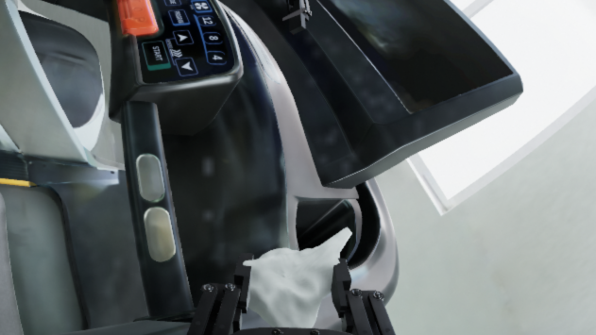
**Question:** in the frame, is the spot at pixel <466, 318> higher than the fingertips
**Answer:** no

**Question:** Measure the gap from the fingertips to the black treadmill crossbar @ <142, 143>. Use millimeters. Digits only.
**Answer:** 209

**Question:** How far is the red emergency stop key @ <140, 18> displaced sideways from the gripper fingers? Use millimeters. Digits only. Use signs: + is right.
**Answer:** -191

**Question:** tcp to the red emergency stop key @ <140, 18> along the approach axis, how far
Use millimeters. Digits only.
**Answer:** 272

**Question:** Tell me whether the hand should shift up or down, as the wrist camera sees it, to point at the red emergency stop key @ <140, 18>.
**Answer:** up

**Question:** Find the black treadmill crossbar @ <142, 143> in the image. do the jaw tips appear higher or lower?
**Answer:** lower

